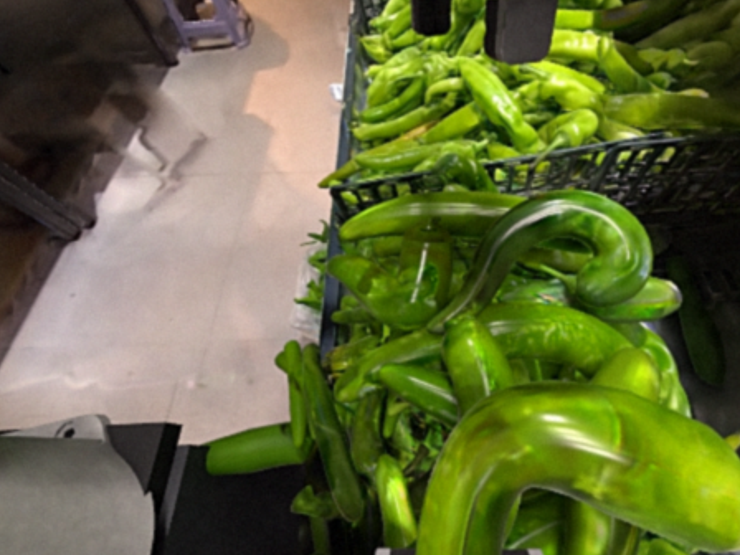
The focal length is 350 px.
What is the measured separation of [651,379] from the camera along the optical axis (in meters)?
0.17

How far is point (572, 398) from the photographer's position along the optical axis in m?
0.11

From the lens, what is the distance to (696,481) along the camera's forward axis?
0.09 meters

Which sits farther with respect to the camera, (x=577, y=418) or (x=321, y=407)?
(x=321, y=407)

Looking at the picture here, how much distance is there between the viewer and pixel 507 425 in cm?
11.6

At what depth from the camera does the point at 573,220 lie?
22.1 centimetres

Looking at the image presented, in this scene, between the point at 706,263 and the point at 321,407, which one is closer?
the point at 321,407

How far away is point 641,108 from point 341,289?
1.351 ft

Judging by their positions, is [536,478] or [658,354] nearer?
[536,478]

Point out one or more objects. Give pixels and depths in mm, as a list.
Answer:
- curved green pepper (621, 435): 102 mm

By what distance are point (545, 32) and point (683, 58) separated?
18.81 inches

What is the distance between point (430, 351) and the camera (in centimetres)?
23.6

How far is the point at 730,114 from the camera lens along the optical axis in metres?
0.28

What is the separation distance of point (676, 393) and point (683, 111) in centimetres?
29.0

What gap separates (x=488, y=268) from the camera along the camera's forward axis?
0.755ft

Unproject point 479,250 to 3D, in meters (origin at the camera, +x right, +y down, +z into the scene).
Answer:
(0.082, -0.020, 0.239)

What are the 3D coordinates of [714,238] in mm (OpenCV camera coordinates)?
(479, -54, 412)

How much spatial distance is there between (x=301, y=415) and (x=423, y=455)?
0.376 ft
